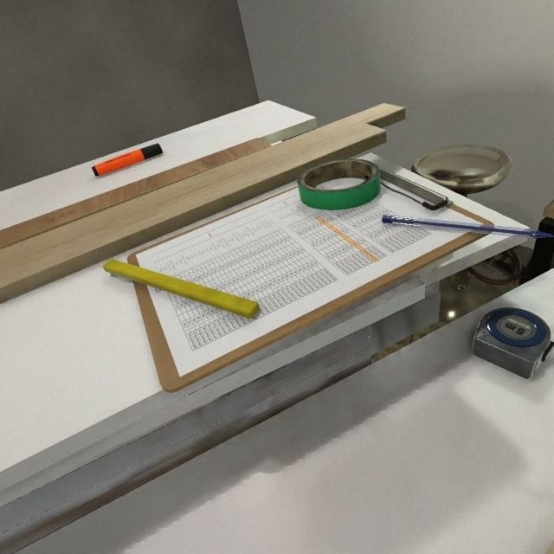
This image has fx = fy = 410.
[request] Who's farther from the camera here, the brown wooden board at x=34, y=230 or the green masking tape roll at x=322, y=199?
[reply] Of the brown wooden board at x=34, y=230 and the green masking tape roll at x=322, y=199, the one with the larger depth is the brown wooden board.
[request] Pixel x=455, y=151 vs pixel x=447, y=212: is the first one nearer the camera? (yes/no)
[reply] No
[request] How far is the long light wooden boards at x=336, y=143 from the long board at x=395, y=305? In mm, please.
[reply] The distance of the long light wooden boards at x=336, y=143 from the long board at x=395, y=305 is about 297 millimetres.
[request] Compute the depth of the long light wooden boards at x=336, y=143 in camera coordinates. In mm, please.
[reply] The depth of the long light wooden boards at x=336, y=143 is 571 millimetres.
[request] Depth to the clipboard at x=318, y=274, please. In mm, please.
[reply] The picture puts the clipboard at x=318, y=274 at a depth of 369 millimetres.
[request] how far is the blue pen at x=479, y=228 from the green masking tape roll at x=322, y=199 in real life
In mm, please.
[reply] A straight line from the green masking tape roll at x=322, y=199 to the blue pen at x=479, y=228 would be 162 millimetres long.
